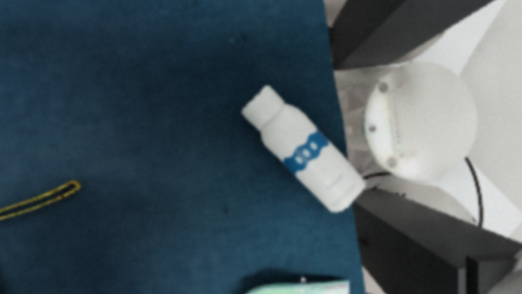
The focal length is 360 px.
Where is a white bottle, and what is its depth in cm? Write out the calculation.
Pixel: (300, 137)
Opposite edges: (272, 116), (352, 200)
Size in pixels = √((352 - 272)² + (200 - 116)²) = 116 px
Physical size ≈ 11.2 cm
Distance from the camera = focal length × physical size / size in pixels = 360 × 11.2 / 116 = 34.8 cm
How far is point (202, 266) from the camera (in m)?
0.387
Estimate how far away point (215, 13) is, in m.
0.375
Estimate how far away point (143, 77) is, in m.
0.369
